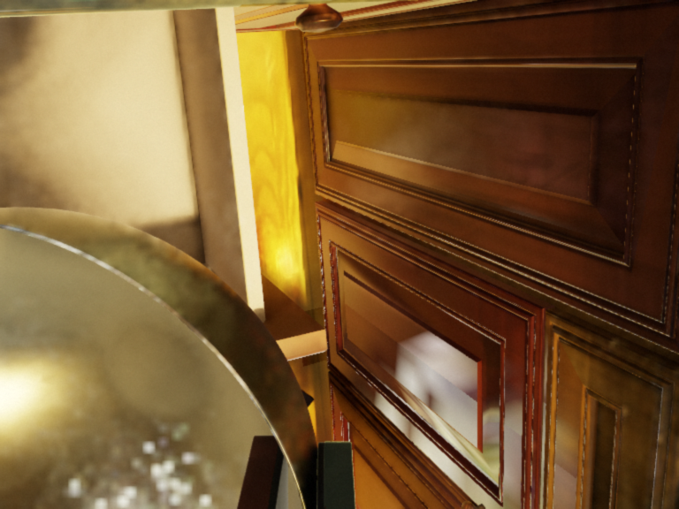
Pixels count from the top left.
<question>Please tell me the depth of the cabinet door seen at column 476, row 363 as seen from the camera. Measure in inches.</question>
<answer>The camera is 30.5 inches from the cabinet door seen at column 476, row 363.</answer>
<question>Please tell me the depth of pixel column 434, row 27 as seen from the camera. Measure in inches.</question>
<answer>The camera is 28.8 inches from pixel column 434, row 27.</answer>
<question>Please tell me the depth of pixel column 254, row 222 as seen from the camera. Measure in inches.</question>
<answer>The camera is 14.4 inches from pixel column 254, row 222.</answer>
